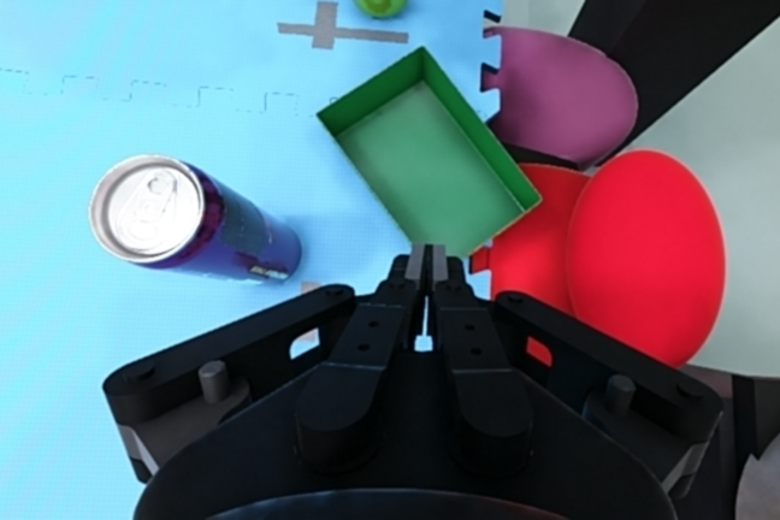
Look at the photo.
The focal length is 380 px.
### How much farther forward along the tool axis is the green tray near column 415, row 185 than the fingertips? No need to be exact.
19 centimetres

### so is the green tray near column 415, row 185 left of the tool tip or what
Yes

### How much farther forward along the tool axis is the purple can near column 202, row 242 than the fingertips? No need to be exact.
4 centimetres

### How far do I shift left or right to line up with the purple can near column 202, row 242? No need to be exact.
Left: 11 centimetres

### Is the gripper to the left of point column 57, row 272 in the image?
No

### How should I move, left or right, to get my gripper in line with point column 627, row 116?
Right

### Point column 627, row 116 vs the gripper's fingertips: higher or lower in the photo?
Higher

